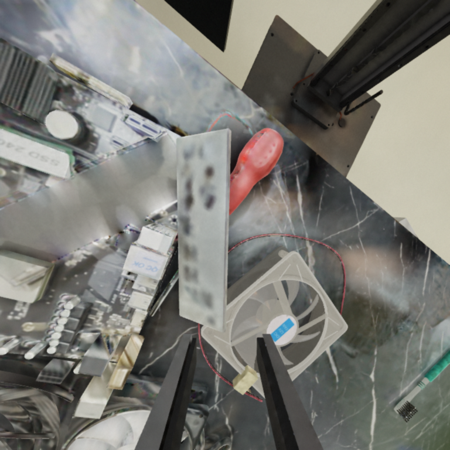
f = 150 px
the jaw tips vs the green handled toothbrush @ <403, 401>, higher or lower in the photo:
higher
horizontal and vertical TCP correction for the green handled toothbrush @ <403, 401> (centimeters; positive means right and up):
(+28.5, -23.0)
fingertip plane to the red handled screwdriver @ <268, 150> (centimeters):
5.5
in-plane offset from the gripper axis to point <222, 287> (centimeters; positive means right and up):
(-0.3, +0.8)
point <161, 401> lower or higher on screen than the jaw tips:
lower
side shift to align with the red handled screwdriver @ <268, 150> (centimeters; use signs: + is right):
+3.5
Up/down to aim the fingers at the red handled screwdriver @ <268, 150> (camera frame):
up
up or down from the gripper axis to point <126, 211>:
up
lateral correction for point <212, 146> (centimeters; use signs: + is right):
-1.0
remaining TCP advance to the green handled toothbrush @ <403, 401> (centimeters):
14.8
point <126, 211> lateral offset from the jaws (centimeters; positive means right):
-8.6
